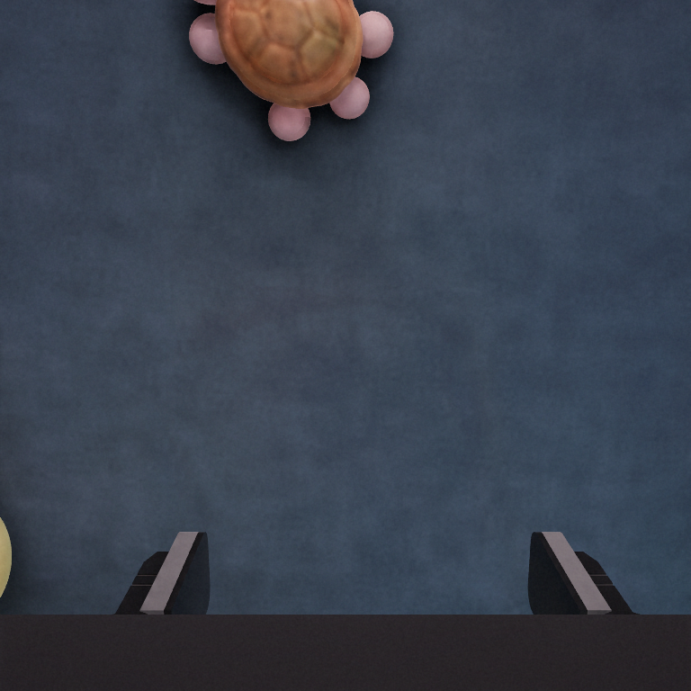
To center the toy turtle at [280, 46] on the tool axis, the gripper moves 28 mm left and 145 mm up.
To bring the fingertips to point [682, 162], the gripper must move 125 mm right, 108 mm up and 105 mm forward.
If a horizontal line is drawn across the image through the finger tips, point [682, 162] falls above it.
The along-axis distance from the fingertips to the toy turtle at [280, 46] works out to 75 mm.
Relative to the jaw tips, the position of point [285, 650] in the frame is lower.
